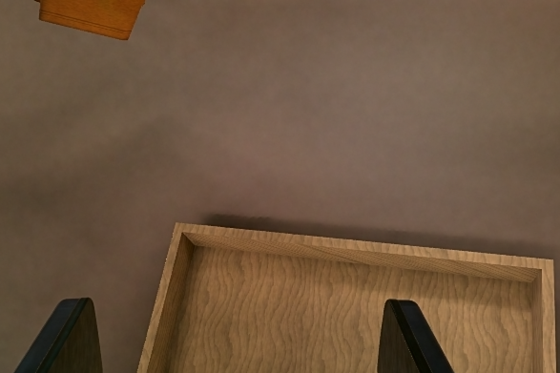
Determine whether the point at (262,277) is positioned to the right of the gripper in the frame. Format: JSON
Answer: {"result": true}
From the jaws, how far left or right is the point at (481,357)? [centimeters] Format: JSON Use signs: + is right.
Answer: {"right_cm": 17.4}
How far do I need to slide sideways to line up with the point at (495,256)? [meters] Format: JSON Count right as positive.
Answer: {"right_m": 0.183}
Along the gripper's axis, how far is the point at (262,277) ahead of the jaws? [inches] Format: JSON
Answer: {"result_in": 13.0}
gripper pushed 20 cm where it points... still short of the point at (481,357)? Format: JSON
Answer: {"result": true}
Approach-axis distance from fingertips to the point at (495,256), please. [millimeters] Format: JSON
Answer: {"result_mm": 272}
